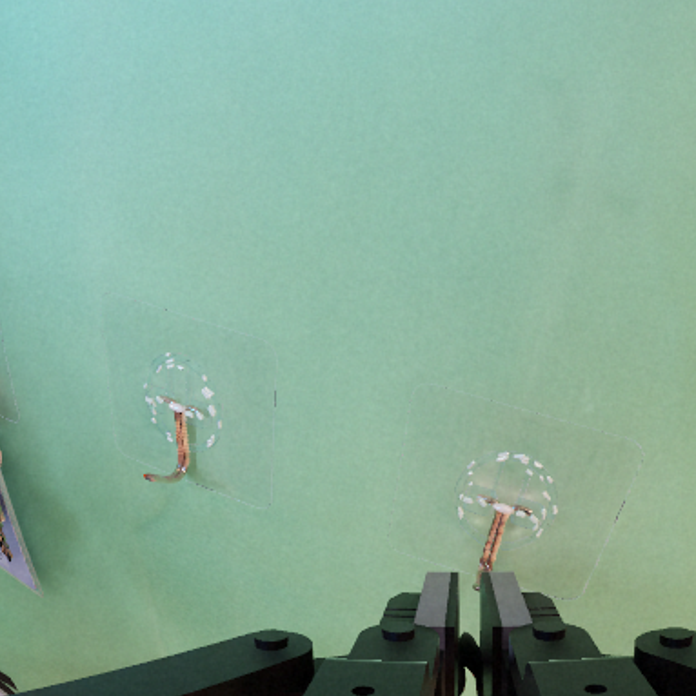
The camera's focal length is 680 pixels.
(1) Looking at this photo, what's the depth of the spot at (606, 489)? Reply in plain English.
Solution: The range from the camera to the spot at (606, 489) is 155mm.
(2) Looking at this photo, what's the depth of the spot at (535, 40)? Reply in plain English.
Solution: The range from the camera to the spot at (535, 40) is 115mm.
(3) Looking at this photo, what's the depth of the wall hook at (200, 413)? Reply in plain English.
Solution: The range from the camera to the wall hook at (200, 413) is 184mm.
(4) Looking at this photo, what's the depth of the spot at (100, 317)? Reply in plain English.
Solution: The range from the camera to the spot at (100, 317) is 190mm.
